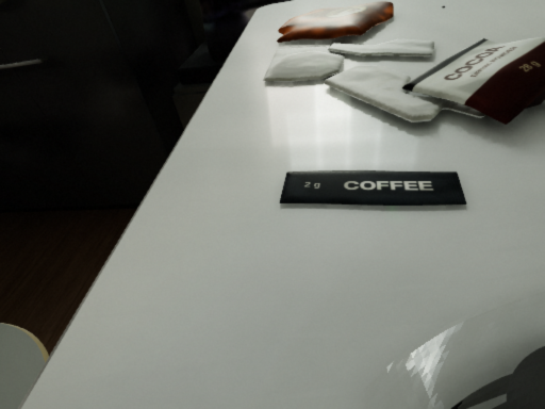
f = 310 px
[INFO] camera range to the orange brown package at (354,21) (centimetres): 44
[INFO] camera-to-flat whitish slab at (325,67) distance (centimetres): 35
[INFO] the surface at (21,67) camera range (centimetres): 98
